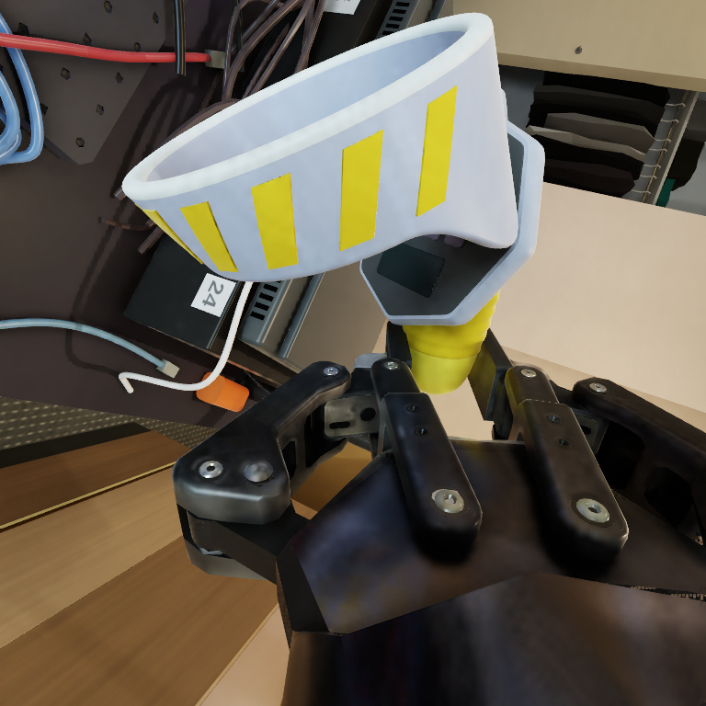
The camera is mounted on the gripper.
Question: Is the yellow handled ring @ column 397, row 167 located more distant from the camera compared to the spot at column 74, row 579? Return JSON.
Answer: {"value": false}

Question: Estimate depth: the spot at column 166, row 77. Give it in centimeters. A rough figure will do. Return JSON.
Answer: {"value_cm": 31}

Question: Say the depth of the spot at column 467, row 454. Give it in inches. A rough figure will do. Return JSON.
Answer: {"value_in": 4}

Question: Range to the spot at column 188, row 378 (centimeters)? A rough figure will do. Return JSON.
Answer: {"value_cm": 45}

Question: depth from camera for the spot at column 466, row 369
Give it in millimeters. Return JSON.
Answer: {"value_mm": 152}

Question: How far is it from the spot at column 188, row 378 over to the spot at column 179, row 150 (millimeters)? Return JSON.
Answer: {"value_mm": 377}

